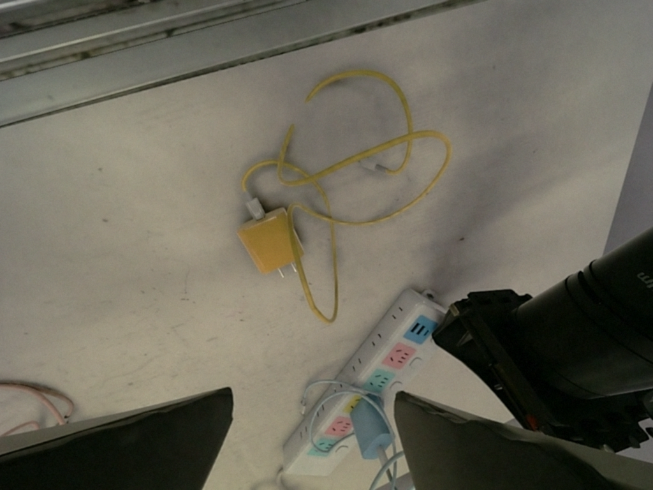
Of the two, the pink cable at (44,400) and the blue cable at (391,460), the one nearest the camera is the blue cable.
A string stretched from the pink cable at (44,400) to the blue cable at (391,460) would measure 31 centimeters.
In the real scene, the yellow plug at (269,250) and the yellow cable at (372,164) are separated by 11 centimeters, point to point.
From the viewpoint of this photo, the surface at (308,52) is 15 centimeters away.
